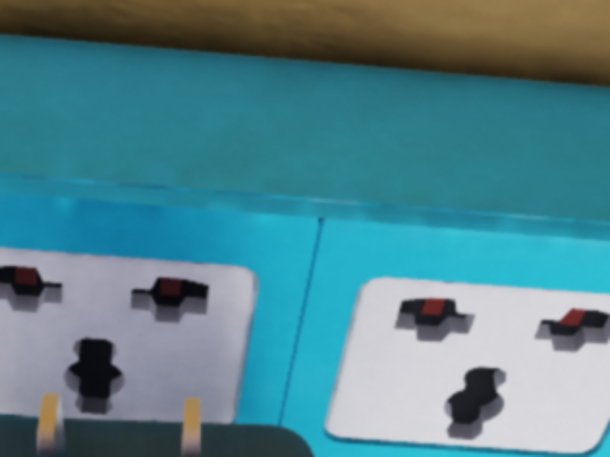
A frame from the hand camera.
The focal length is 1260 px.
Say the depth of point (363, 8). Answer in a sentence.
Looking through the camera, point (363, 8) is about 155 millimeters away.

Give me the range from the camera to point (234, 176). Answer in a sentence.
The range from the camera to point (234, 176) is 140 millimeters.

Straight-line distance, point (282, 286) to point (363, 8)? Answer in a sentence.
A string stretched from point (282, 286) to point (363, 8) would measure 36 millimeters.

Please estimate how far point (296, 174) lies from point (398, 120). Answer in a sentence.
In the real scene, point (296, 174) and point (398, 120) are separated by 17 millimeters, point to point.

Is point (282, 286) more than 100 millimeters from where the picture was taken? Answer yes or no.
Yes.

